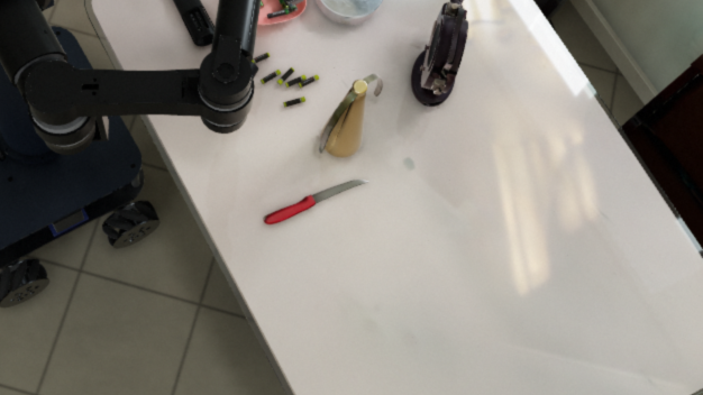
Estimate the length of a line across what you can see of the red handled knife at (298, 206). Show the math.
True size ≈ 19.9 cm
Opposite edges: (265, 222), (358, 179)
Size in the image = √((358 - 265)² + (222 - 179)²) = 102 px
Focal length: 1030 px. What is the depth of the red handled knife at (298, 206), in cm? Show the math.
Depth = focal length × true size / size in the image = 1030 × 19.9 / 102 = 201.0 cm
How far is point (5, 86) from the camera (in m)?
2.12
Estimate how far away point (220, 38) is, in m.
1.46
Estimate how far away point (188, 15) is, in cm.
204.1
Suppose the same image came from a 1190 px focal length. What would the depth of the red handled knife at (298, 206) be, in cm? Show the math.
Depth = focal length × true size / size in the image = 1190 × 19.9 / 102 = 232.2 cm
